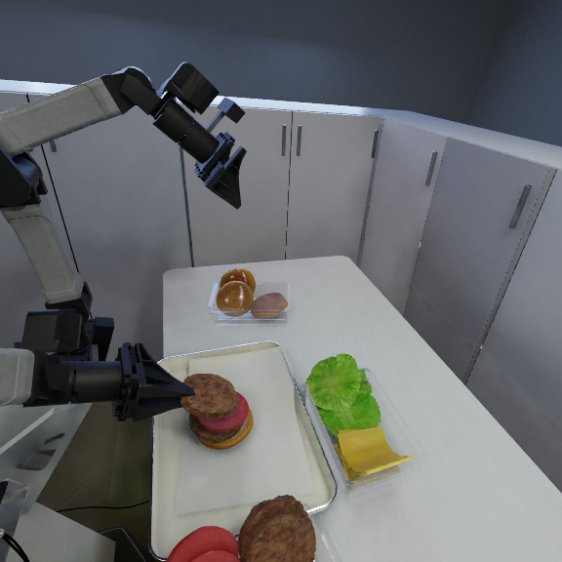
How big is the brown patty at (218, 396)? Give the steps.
Physical size ≈ 7.8 cm
Edges: (186, 396), (236, 396)
Size in the image = 236 - 186 = 50 px
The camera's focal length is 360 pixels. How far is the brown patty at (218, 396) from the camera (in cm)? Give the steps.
Depth = focal length · physical size / size in the image = 360 · 7.8 / 50 = 56.2 cm
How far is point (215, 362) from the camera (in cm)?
72.7
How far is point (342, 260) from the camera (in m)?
1.23
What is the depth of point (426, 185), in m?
1.19
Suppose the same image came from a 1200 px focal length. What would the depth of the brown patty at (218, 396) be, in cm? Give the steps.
Depth = focal length · physical size / size in the image = 1200 · 7.8 / 50 = 187.2 cm
